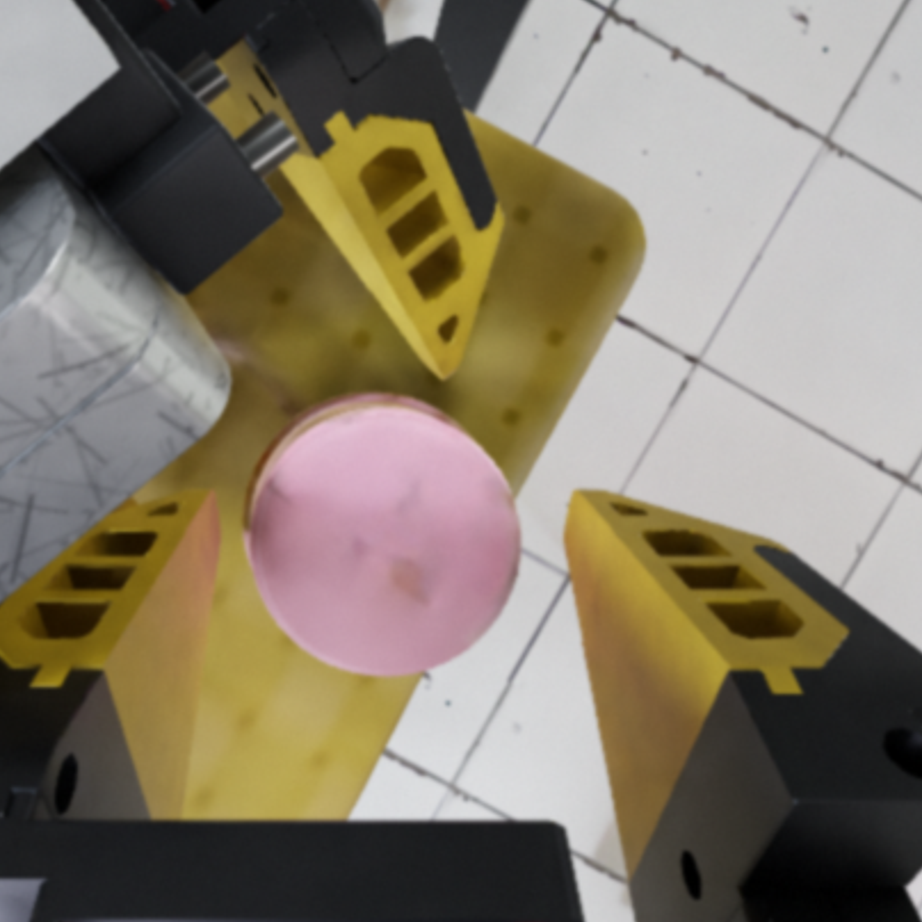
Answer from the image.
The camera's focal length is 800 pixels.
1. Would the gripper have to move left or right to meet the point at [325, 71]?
Left.
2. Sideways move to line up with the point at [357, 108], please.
0.7 cm to the left.
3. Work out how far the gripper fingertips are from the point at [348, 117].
7.3 cm.
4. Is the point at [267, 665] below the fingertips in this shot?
Yes.
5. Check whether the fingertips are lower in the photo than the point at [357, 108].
Yes.
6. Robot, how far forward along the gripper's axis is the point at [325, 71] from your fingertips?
1.1 cm.
